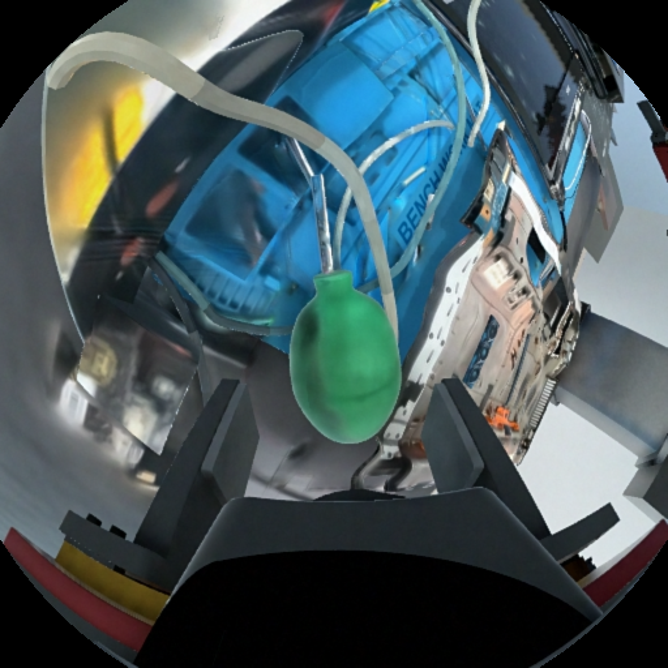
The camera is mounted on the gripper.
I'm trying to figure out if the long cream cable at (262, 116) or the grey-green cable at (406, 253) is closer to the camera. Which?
long cream cable
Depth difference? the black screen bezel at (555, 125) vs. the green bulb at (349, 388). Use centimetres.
3.6
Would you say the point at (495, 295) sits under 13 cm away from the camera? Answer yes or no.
no
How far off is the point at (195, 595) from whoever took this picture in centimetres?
1.0
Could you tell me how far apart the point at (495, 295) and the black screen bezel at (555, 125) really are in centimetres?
20.8
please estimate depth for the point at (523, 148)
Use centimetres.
16.3
